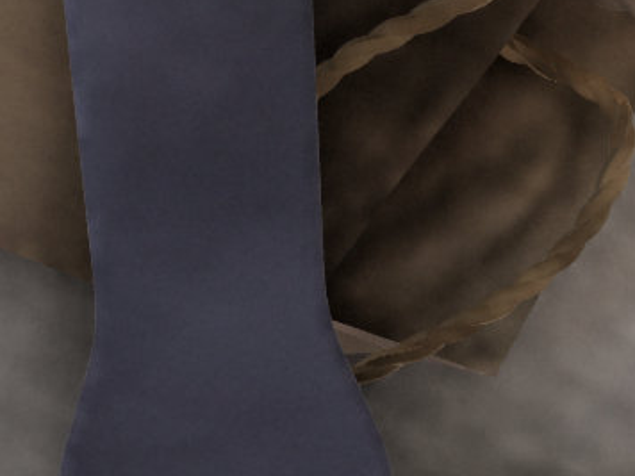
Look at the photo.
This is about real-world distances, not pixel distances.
**Question:** For the log: distance between the spot at column 13, row 179 and the spot at column 291, row 6?
**Answer:** 4.5 cm.

**Question:** Estimate the distance between the camera and the spot at column 291, row 6.
**Answer:** 11.6 cm.

**Question:** What's the spatial distance between the spot at column 434, row 8 and the spot at column 259, row 305?
**Answer:** 3.8 cm.

**Question:** What depth would a depth sensor at the camera report for the spot at column 600, row 70?
**Answer:** 14.9 cm.

**Question:** Need depth of the spot at column 13, row 179 from the camera.
**Answer:** 14.0 cm.

**Question:** From where this photo was taken, how far away is the spot at column 313, row 214?
**Answer:** 12.1 cm.

